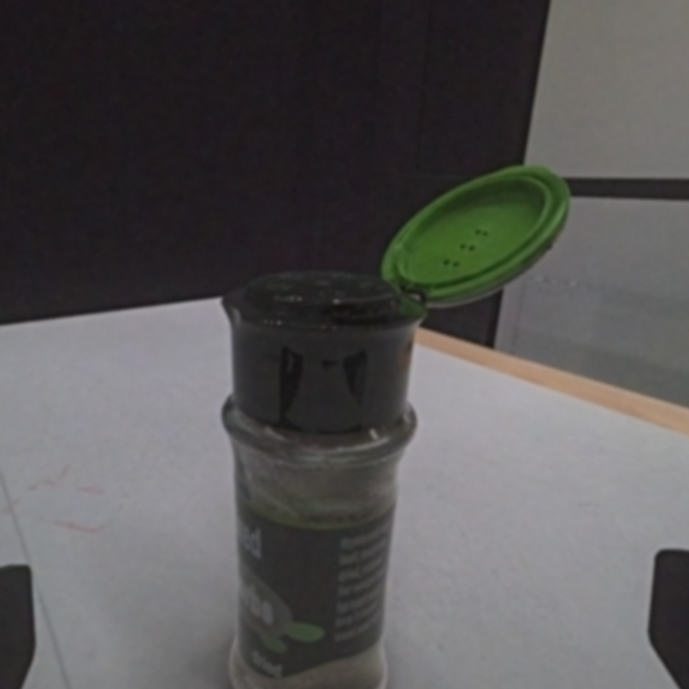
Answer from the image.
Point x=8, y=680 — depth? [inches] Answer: 2.5 in
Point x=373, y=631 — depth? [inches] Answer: 4.8 in
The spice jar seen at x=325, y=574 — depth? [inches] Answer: 4.2 in
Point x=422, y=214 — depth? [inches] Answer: 5.4 in
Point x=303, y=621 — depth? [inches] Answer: 4.4 in
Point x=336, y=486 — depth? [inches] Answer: 4.0 in
